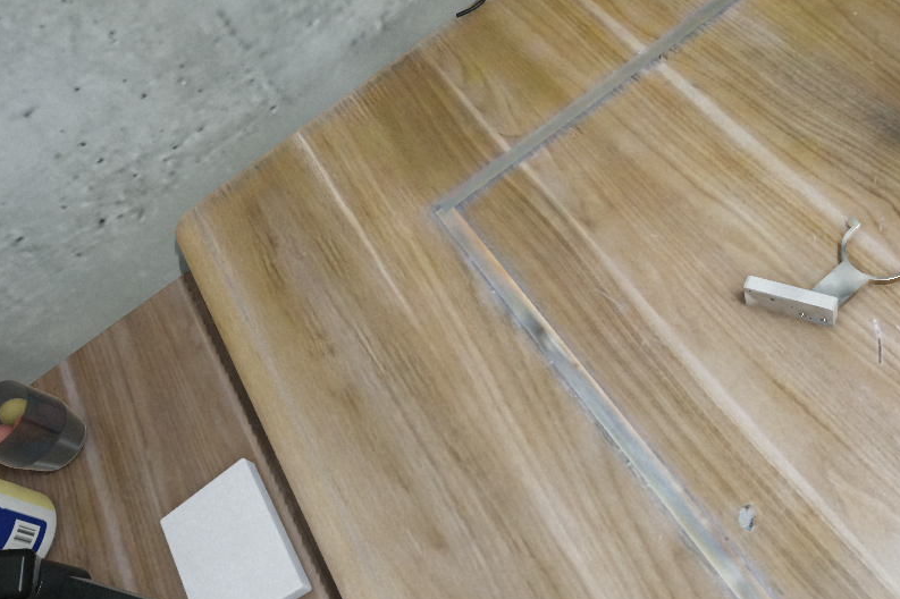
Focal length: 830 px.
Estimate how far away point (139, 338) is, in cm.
98.9
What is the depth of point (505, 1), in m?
0.950
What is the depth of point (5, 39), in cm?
73.8
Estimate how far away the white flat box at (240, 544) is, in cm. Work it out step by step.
Actual size ~ 10.9 cm
Edges: (179, 573), (282, 525)
Apparent size = sqrt((282 - 179)**2 + (573 - 525)**2) = 114 px
Depth = focal length * actual size / apparent size = 830 * 10.9 / 114 = 79.4 cm
